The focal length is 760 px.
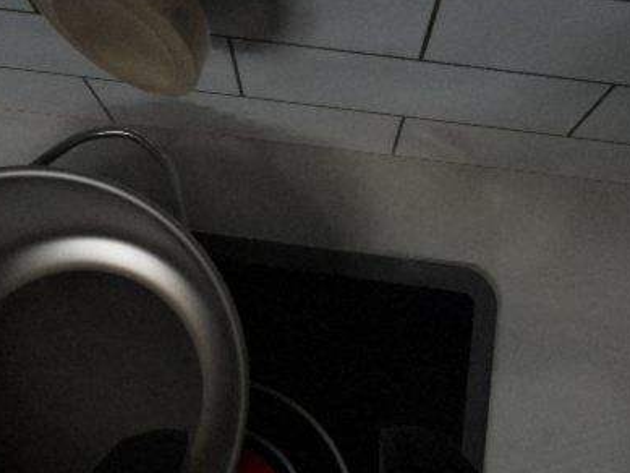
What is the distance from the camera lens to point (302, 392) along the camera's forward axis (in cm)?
24.1

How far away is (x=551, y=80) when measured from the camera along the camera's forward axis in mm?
192

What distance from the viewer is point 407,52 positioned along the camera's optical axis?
7.42 inches

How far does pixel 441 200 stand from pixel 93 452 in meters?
0.140

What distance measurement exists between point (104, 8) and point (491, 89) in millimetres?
104

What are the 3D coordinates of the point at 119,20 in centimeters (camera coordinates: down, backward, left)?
(-4.3, -15.1, 3.9)

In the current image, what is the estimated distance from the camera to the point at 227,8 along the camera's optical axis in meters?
0.179

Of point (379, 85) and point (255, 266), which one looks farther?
point (255, 266)

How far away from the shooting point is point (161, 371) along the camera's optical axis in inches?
9.51

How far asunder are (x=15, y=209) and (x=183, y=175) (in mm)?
58

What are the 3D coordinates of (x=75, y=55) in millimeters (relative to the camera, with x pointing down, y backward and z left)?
(-51, -217, 68)

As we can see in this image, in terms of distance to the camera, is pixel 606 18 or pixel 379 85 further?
pixel 379 85

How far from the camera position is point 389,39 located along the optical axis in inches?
7.22

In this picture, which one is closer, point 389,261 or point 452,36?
point 452,36

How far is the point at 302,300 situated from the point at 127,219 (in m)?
0.062

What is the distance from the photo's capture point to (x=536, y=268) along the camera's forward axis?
253mm

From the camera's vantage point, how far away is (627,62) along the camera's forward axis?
178mm
